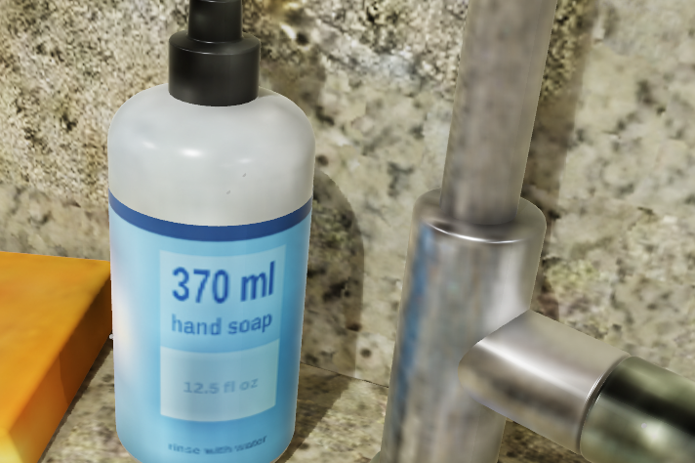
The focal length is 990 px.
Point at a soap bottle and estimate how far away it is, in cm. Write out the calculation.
Location: (209, 206)
Endpoints: (108, 205), (312, 205)
Apparent span = 312 - 108 = 204 px
Physical span: about 6.2 cm
Depth = focal length * physical span / apparent span = 990 * 6.2 / 204 = 30.1 cm
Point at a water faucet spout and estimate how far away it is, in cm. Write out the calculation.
Location: (501, 131)
Endpoints: (459, 63), (542, 78)
Apparent span = sqrt((542 - 459)^2 + (78 - 63)^2) = 84 px
Physical span: about 2.2 cm
Depth = focal length * physical span / apparent span = 990 * 2.2 / 84 = 25.9 cm
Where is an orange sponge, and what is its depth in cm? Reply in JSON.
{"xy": [42, 320], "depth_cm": 37.5}
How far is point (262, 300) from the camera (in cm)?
30.3
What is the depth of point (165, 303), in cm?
29.9
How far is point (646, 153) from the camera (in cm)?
31.4
